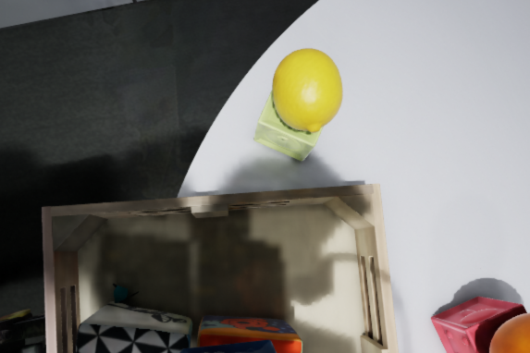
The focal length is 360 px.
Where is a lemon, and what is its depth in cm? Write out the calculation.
Position in the image: (319, 78)
Opposite edges: (307, 48), (307, 131)
Apparent size = 131 - 48 = 83 px
True size: about 5.9 cm
Distance from the camera = focal length * true size / apparent size = 360 * 5.9 / 83 = 25.6 cm
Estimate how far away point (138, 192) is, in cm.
109.7
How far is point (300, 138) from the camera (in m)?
0.309
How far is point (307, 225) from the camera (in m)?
0.350
